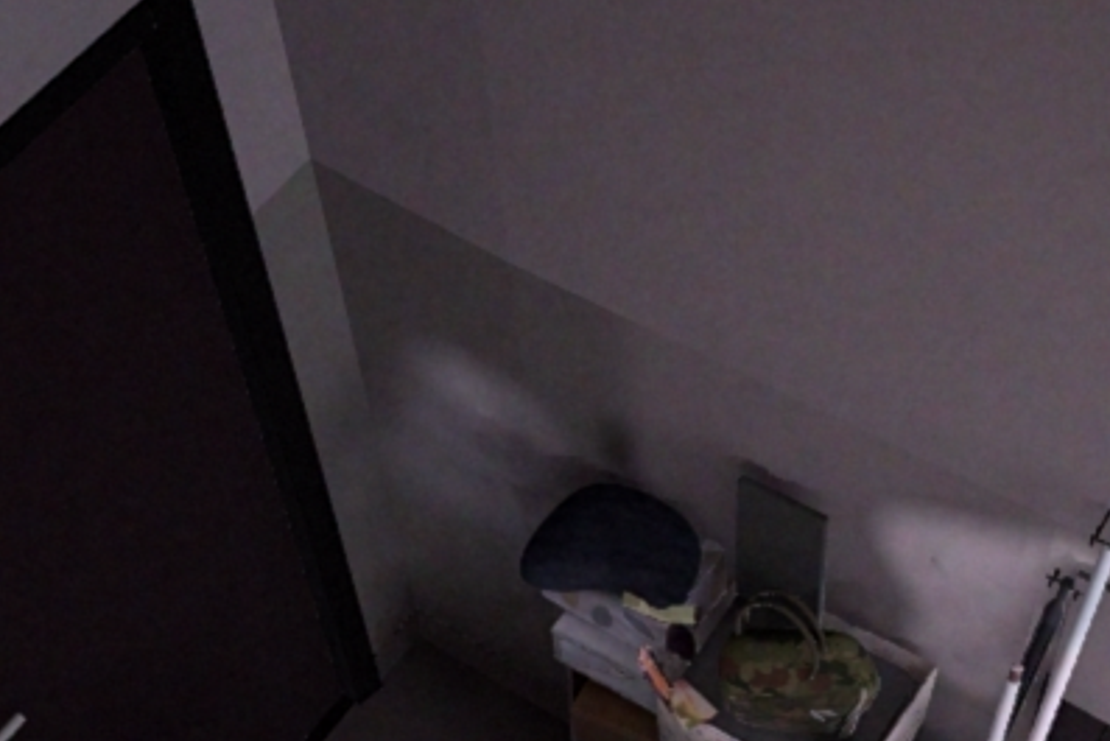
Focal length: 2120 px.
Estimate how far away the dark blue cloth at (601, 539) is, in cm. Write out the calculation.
True span ≈ 28.3 cm
Edges: (537, 529), (701, 556)
Apparent span = √((701 - 537)² + (556 - 529)²) = 166 px
Depth = focal length · true span / apparent span = 2120 · 28.3 / 166 = 361.4 cm
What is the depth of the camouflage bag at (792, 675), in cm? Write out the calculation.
True span ≈ 25.6 cm
Edges: (731, 634), (857, 719)
Apparent span = √((857 - 731)² + (719 - 634)²) = 152 px
Depth = focal length · true span / apparent span = 2120 · 25.6 / 152 = 357.1 cm
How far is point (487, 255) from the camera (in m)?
3.391
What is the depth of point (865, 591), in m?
3.539
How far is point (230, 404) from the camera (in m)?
3.718
